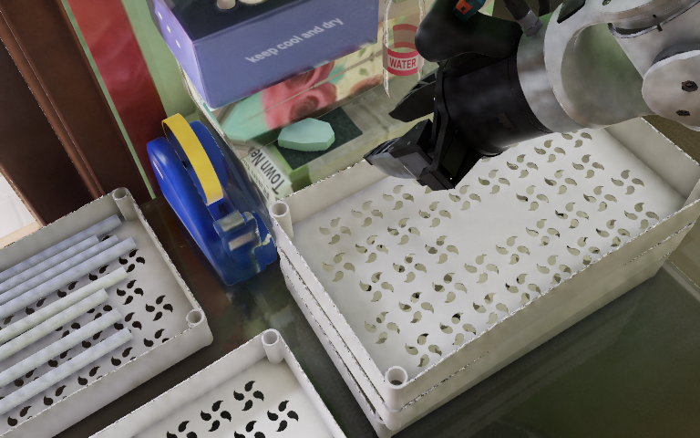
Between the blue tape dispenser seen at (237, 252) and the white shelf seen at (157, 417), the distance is 17.5 centimetres.
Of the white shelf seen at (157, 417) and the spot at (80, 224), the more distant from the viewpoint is the spot at (80, 224).
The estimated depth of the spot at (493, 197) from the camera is 64.7 centimetres.
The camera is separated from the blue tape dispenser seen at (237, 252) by 69.0 centimetres.
